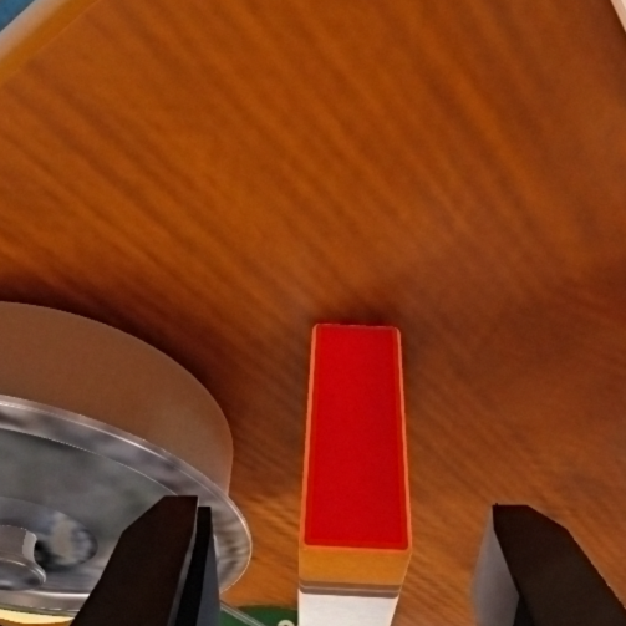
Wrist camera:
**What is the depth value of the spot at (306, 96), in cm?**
Depth: 9.9 cm.

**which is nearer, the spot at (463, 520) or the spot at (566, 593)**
The spot at (566, 593) is closer.

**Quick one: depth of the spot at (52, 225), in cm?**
Estimated at 12.0 cm.

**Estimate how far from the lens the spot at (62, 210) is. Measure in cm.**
11.7 cm from the camera.

